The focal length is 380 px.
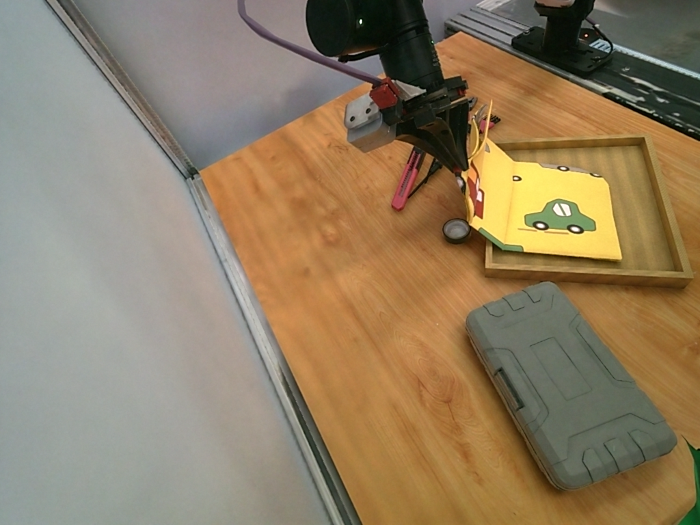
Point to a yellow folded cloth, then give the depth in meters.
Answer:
(535, 202), 0.561 meters

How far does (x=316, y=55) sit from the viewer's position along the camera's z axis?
0.300 metres

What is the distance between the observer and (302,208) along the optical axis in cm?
70.1

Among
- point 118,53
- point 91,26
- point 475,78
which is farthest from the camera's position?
point 475,78

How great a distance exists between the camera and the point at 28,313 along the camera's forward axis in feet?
0.608

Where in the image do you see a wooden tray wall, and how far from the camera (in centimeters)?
[521, 269], 50.4 centimeters

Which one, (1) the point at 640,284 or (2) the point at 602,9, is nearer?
(1) the point at 640,284

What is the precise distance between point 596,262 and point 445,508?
35.6 cm

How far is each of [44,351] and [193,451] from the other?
117mm

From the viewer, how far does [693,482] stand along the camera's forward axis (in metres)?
0.366

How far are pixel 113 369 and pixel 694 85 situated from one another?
0.912 metres

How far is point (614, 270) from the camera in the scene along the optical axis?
0.475m

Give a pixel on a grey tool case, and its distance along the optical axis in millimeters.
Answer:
[561,407], 382 millimeters

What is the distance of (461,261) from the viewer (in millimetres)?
561

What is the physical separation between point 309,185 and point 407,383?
1.371ft

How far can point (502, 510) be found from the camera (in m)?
0.387

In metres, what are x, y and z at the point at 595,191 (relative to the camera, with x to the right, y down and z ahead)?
(0.352, -0.102, 0.551)

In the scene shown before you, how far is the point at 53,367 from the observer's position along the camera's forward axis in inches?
7.11

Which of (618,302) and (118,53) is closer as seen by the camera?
(618,302)

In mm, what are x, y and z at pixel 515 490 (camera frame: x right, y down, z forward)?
(170, 234, 394)
